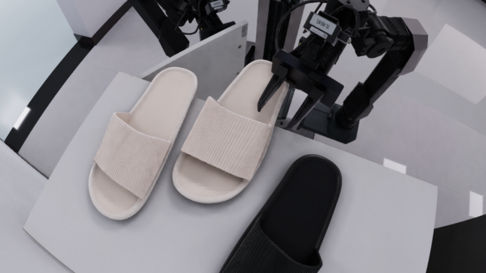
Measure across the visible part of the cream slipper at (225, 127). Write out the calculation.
Real size ≈ 10.3 cm
Edges: (199, 114), (267, 149)
Size in pixels = sqrt((267 - 199)^2 + (149 - 114)^2) = 76 px
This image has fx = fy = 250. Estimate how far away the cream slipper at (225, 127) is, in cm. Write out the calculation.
Depth = focal length * real size / size in pixels = 250 * 10.3 / 76 = 33.9 cm
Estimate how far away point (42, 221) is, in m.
0.298
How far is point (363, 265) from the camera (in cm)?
25.6
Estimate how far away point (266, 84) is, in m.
0.392
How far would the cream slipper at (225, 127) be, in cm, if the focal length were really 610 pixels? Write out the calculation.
Depth = focal length * real size / size in pixels = 610 * 10.3 / 76 = 82.7 cm
